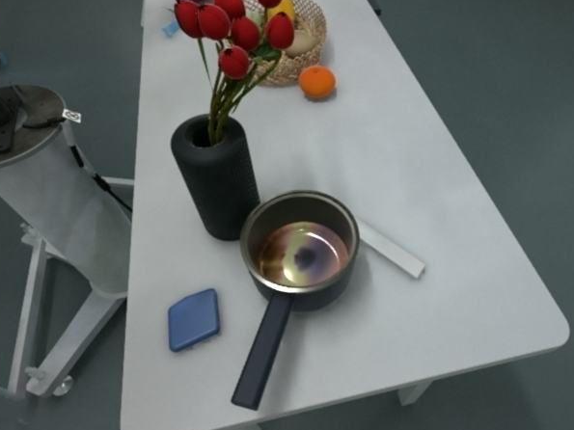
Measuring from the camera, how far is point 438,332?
0.560m

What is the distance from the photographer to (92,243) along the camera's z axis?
1.137 meters

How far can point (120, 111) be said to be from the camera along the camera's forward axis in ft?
6.648

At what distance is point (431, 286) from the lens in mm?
599

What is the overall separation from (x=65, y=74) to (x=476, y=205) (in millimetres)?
2223

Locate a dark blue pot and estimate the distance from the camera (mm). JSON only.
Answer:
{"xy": [311, 273], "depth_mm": 618}

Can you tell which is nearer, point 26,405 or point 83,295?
point 26,405

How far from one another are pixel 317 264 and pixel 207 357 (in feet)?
0.645

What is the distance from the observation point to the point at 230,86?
0.497 m

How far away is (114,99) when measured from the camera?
2078 mm

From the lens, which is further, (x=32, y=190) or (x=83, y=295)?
(x=83, y=295)

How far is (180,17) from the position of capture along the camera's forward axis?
0.426m

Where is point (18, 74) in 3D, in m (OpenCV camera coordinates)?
(-1.332, -0.718, 2.237)

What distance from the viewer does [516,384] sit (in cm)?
118.3

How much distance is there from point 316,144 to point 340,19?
0.453 m

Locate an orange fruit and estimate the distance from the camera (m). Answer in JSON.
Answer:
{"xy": [317, 85], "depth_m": 0.821}

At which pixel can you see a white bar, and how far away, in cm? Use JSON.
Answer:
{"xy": [405, 264], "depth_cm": 61.2}

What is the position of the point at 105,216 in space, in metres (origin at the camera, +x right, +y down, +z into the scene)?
(-0.456, 0.000, 1.125)

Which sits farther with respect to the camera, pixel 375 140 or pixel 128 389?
pixel 375 140

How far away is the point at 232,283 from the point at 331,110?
1.370 feet
